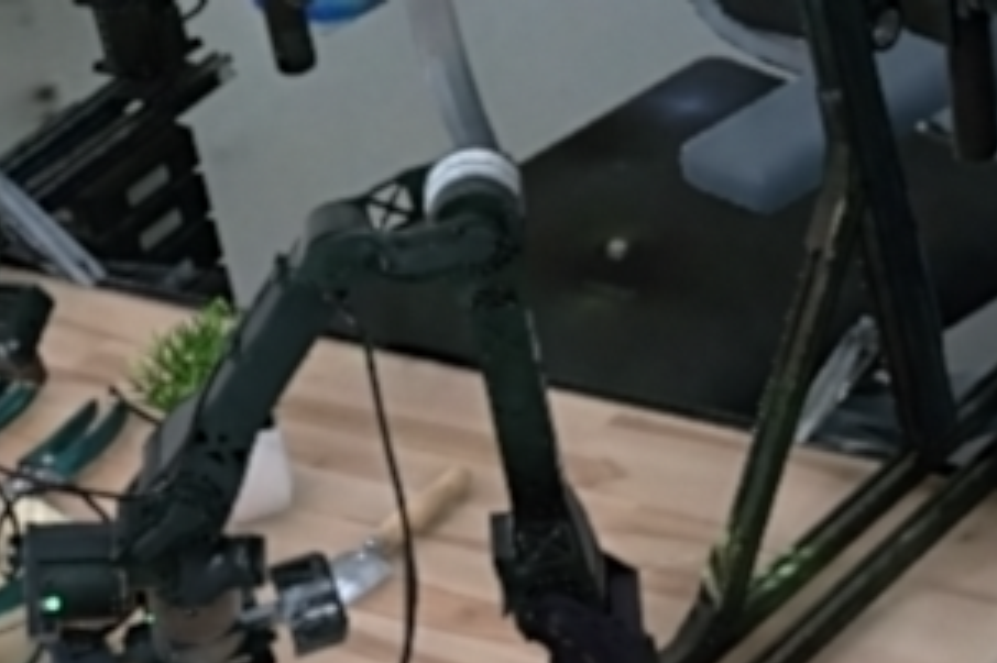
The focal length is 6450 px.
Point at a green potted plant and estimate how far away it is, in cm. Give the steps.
Position in the image: (183, 377)
Endpoints: (138, 392), (220, 318)
Apparent size = sqrt((220 - 138)**2 + (392 - 318)**2) = 110 px
Actual size ~ 7.5 cm
Distance from the camera = focal length * actual size / apparent size = 6450 * 7.5 / 110 = 439.8 cm
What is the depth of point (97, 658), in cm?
401.2
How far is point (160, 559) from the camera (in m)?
3.886
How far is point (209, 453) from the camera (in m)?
3.861
